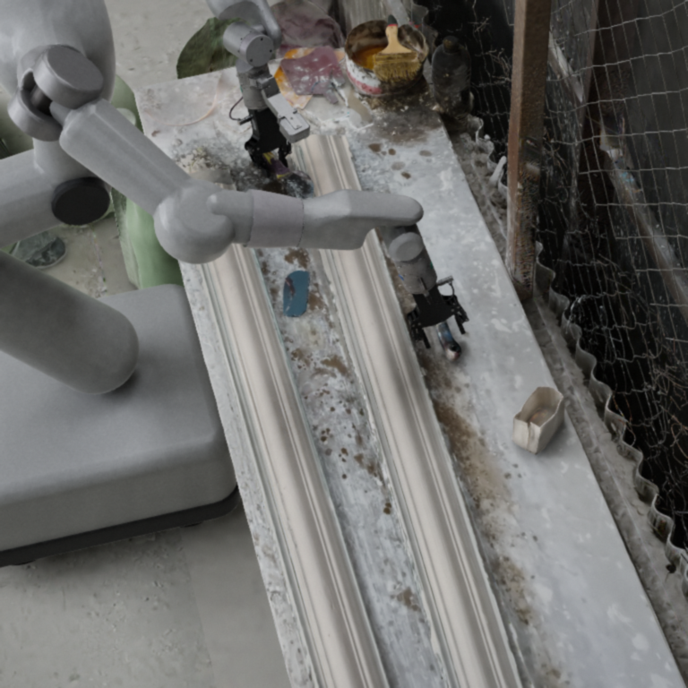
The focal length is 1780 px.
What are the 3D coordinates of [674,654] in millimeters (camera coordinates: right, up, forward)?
(509, -479, 2742)

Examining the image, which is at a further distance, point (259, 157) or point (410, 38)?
point (410, 38)

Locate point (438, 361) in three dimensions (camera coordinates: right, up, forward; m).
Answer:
(0.160, -0.030, 3.016)

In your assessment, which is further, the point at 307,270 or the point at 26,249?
the point at 26,249

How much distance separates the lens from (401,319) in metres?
3.063

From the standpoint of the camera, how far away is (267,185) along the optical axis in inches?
130.17

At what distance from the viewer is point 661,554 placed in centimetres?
285.1

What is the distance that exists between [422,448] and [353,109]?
0.848 m

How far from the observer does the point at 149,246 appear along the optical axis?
12.590 ft

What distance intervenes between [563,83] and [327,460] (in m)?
0.941

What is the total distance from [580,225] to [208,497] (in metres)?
0.924

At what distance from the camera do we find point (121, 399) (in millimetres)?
3557

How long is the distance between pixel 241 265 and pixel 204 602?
79.4 centimetres

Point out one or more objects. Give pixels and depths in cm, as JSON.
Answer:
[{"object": "white molding", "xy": [355, 664], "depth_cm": 261.7}, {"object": "paint brush", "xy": [401, 64], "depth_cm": 338.9}, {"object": "beige open-topped container", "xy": [541, 425], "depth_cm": 284.0}, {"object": "black grimy bottle", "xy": [456, 73], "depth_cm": 335.0}, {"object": "mauve plastic scraper", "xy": [319, 80], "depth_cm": 348.5}, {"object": "blue scraper blade", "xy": [292, 296], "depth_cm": 312.1}]

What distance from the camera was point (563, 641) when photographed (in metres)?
2.651

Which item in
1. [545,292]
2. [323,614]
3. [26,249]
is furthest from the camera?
[26,249]

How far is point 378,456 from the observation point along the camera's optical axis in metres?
2.888

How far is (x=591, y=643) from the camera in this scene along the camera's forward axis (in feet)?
8.685
